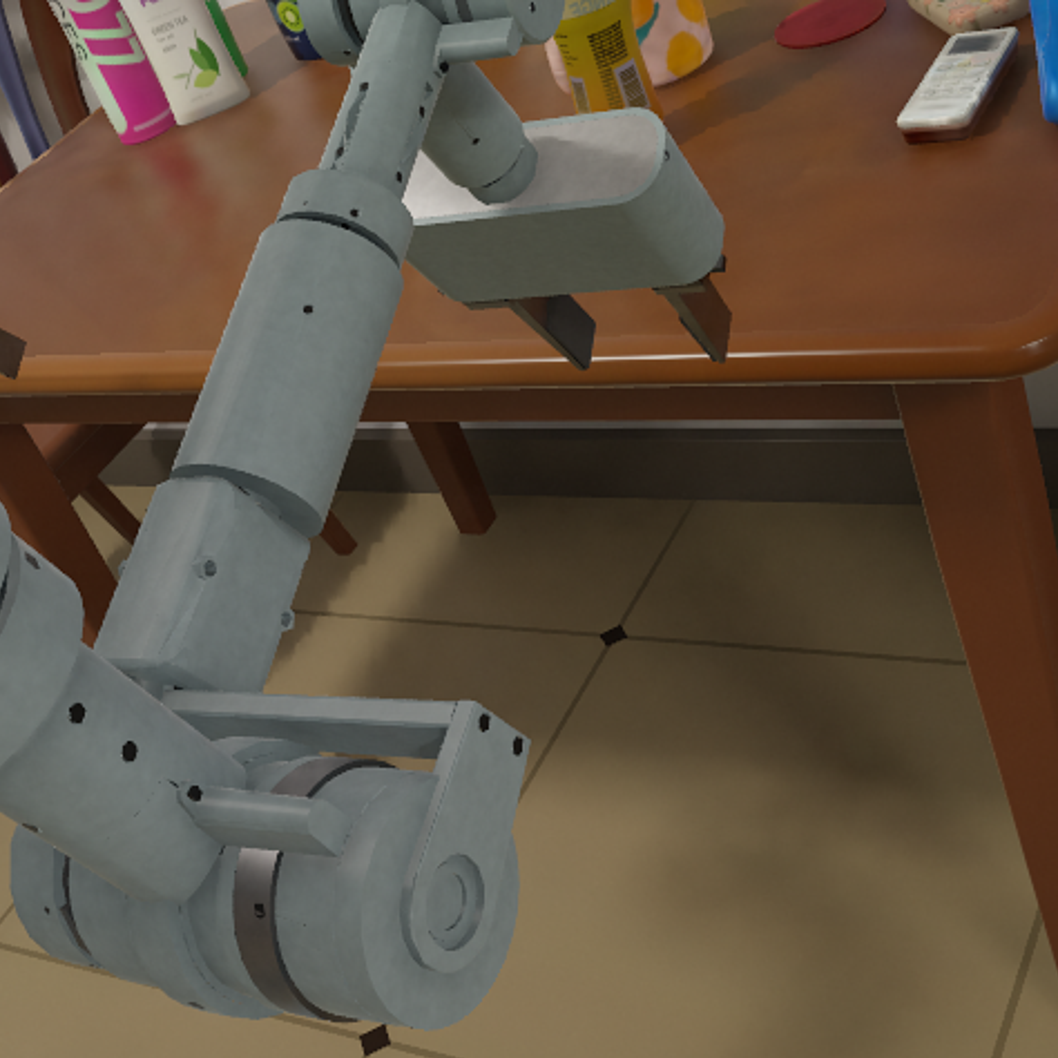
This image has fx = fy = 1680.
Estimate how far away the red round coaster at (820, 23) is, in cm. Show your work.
Physical size ≈ 9.0 cm
Opposite edges: (774, 35), (885, 7)
Size in pixels = √((885 - 774)² + (35 - 7)²) = 114 px
Distance from the camera = focal length × physical size / size in pixels = 1680 × 9.0 / 114 = 132.6 cm
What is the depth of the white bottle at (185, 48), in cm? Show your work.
Physical size ≈ 7.3 cm
Opposite edges: (153, 64), (218, 33)
Size in pixels = √((218 - 153)² + (64 - 33)²) = 72 px
Distance from the camera = focal length × physical size / size in pixels = 1680 × 7.3 / 72 = 170.3 cm
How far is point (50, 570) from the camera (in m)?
0.395
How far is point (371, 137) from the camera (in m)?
0.593
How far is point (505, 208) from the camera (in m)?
0.760
